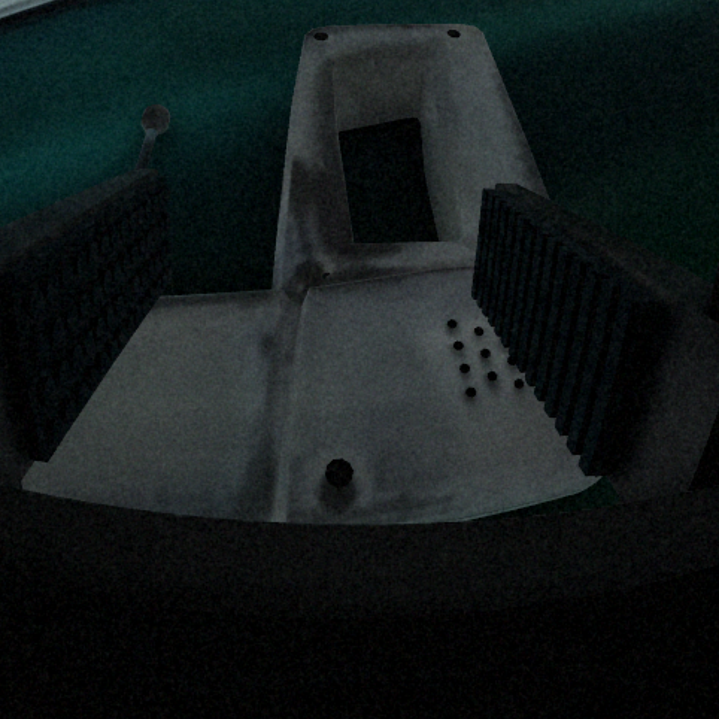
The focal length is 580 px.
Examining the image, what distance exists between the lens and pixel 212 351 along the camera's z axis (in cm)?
13.7

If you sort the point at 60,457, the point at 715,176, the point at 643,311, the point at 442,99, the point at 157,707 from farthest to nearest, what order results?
the point at 715,176, the point at 442,99, the point at 60,457, the point at 643,311, the point at 157,707

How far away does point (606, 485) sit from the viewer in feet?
0.603

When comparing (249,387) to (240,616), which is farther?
(249,387)

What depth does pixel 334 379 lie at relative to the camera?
0.445 ft

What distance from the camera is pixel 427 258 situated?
164mm

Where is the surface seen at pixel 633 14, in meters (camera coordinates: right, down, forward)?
(0.192, -0.222, 0.312)

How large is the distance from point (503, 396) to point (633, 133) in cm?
20.0

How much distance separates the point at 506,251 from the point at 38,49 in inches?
11.56

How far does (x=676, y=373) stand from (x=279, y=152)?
8.32 inches

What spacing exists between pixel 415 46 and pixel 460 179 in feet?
0.249

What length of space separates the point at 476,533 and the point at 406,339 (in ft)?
0.389

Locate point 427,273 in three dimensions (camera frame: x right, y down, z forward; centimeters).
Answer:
(1.9, -2.3, 15.7)

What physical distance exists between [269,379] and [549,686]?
0.122 meters

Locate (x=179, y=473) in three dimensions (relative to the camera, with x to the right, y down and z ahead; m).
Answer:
(-0.039, 0.027, 0.125)

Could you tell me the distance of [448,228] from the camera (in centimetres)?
19.3

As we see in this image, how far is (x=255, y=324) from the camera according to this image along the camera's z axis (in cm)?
14.2

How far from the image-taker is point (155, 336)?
0.138 metres

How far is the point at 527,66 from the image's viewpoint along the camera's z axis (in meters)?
0.272

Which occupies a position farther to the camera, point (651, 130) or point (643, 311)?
point (651, 130)

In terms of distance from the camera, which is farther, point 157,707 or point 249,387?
point 249,387

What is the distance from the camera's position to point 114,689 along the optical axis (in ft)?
0.051

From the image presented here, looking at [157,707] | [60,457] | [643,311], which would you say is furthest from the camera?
[60,457]
